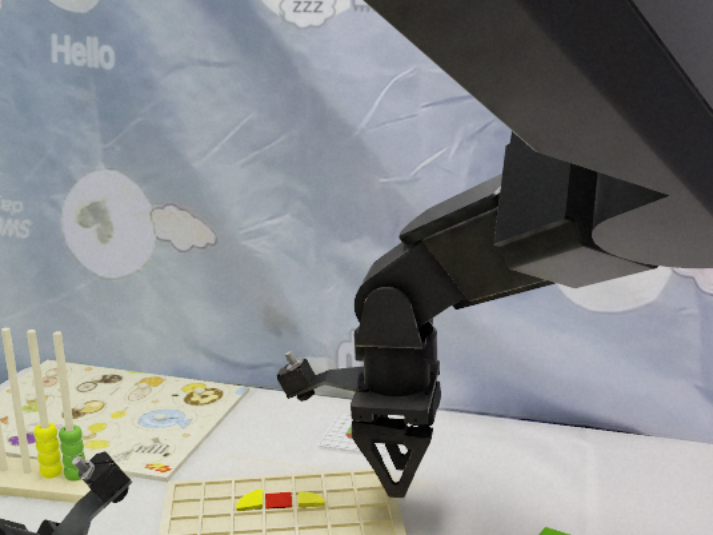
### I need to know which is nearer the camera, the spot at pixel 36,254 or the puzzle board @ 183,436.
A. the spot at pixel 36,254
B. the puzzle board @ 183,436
B

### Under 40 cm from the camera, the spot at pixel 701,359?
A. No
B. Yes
A

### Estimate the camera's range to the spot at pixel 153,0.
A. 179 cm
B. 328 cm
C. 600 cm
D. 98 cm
D

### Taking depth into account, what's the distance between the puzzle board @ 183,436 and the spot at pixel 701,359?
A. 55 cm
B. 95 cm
A

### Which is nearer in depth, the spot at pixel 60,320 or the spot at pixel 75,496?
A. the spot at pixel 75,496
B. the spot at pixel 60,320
A

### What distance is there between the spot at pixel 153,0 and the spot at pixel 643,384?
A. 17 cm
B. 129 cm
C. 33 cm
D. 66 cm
D

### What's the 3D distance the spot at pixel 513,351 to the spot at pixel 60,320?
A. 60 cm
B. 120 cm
A

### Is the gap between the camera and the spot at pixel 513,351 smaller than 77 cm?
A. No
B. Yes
A

